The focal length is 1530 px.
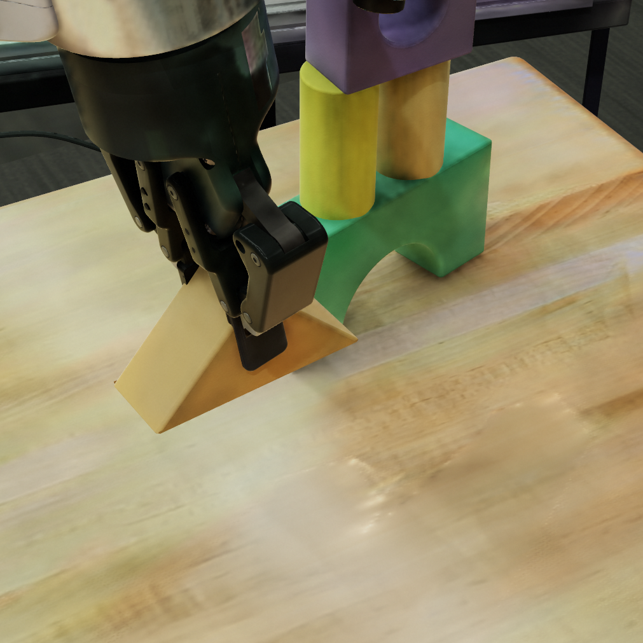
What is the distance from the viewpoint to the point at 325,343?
2.180 feet

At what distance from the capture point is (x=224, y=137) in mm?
539

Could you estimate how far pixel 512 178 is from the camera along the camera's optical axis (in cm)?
92.7

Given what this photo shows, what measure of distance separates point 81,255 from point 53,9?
383mm

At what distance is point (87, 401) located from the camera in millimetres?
776

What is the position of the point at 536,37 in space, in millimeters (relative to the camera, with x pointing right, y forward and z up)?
(186, 1327, 246)

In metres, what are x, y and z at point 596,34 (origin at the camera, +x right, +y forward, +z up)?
(0.256, 1.425, 0.267)

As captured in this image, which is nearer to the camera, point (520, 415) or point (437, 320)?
point (520, 415)

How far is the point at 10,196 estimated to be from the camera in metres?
2.557

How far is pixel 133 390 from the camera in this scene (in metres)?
0.646

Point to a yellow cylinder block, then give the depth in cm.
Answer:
[339, 120], 72.8 cm

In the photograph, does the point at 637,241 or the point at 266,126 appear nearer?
the point at 637,241

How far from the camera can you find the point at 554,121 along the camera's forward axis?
3.200 feet

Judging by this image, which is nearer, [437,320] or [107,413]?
[107,413]

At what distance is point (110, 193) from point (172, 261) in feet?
0.966

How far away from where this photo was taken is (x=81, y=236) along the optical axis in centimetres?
88.4

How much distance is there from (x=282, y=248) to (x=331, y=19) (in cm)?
19.2

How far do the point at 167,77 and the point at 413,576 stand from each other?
0.276m
